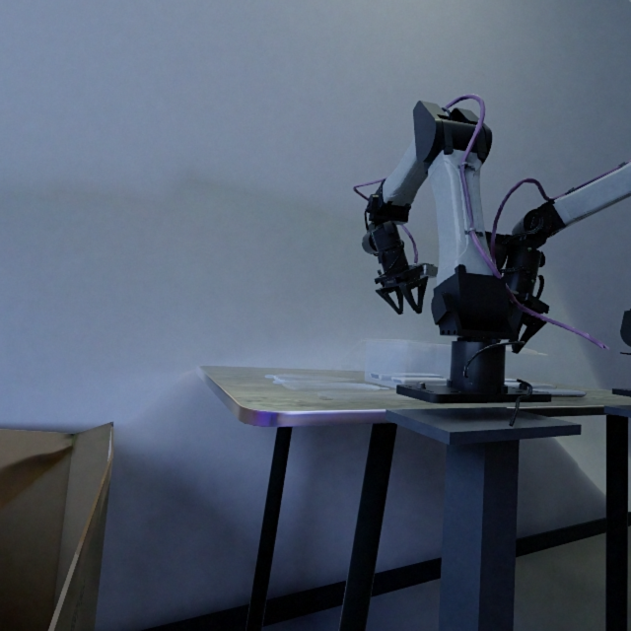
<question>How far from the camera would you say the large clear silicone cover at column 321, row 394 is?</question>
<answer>56 cm</answer>
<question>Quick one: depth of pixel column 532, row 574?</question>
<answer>136 cm</answer>
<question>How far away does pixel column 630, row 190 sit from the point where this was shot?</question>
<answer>65 cm</answer>
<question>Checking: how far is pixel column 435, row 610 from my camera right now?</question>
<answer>113 cm</answer>
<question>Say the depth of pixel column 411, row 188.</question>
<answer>70 cm</answer>
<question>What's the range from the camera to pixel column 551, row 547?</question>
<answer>156 cm</answer>
